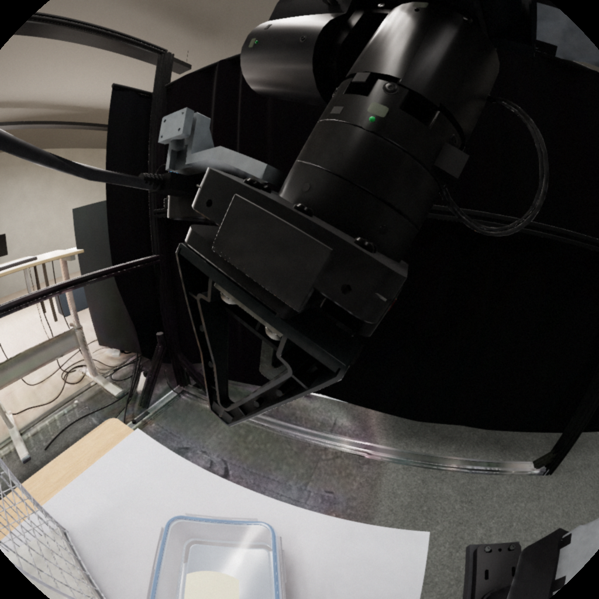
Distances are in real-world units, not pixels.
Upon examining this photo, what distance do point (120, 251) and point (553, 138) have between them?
5.805 ft

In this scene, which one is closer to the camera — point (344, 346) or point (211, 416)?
point (344, 346)

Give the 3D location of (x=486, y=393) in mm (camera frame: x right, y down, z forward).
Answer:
(701, 353, 792)

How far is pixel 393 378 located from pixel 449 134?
99.3cm

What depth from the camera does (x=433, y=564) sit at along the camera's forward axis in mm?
496

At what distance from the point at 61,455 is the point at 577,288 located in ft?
4.781

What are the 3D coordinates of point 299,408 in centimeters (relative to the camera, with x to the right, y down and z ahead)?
(-0.2, 58.0, 135.8)

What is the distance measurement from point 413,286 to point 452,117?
0.830 meters

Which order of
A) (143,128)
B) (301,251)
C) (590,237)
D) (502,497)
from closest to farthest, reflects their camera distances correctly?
(301,251) → (590,237) → (502,497) → (143,128)

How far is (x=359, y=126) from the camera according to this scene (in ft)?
0.231

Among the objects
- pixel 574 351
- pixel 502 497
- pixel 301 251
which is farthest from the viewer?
pixel 502 497

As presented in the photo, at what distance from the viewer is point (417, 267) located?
0.807 meters

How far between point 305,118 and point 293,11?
2.734ft

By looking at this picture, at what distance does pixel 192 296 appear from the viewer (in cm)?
9.2

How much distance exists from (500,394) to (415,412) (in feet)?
1.163

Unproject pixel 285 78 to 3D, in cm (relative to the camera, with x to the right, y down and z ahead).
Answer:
(-0.7, -11.1, 10.2)

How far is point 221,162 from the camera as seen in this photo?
0.109m

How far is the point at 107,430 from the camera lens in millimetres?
395

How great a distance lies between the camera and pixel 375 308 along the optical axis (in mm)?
58

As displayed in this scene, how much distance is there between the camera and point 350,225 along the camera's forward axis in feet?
0.261

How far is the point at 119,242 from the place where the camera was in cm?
103.8

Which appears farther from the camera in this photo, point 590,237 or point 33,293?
point 33,293

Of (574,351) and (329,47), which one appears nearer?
(329,47)
